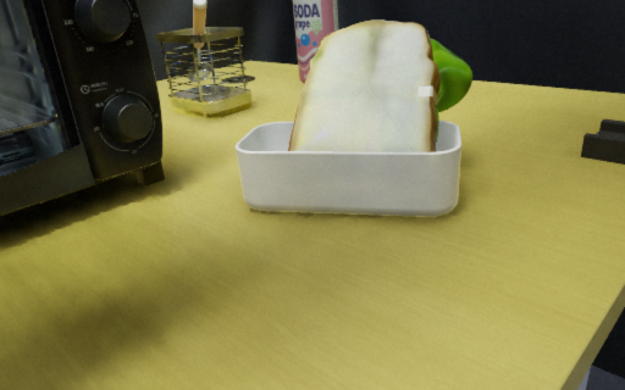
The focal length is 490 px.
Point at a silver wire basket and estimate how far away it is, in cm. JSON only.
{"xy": [215, 95], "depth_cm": 69.0}
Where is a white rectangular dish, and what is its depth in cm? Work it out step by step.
Pixel: (275, 189)
Edges: (239, 168), (460, 168)
Apparent size = 460 − 239 = 221 px
Actual size ≈ 14.9 cm
Distance = focal length × actual size ÷ apparent size = 490 × 14.9 ÷ 221 = 33.0 cm
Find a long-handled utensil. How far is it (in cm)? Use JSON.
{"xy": [200, 23], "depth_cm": 54.6}
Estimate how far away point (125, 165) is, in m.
0.378
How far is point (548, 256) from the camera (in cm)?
27.8
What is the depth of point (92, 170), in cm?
36.8
